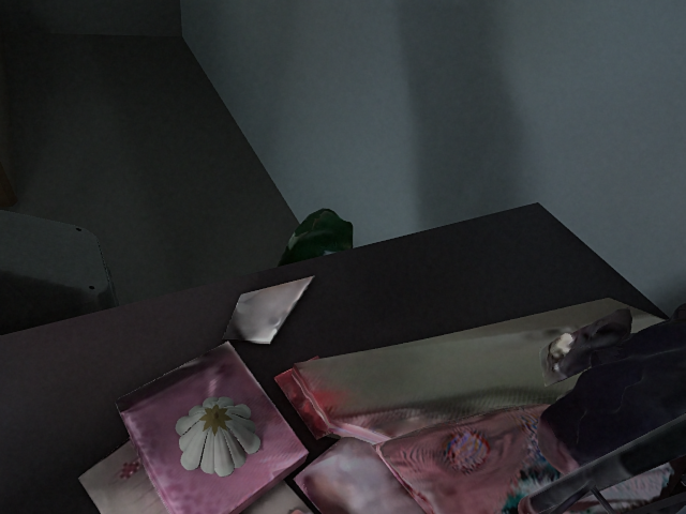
Edge to edge, the white flower ornament spans 57 mm.
Of the pink small carton and the red grey packet at (307, 413), the one farther from the camera is the red grey packet.
The estimated depth of the white flower ornament from the camera is 312 mm.
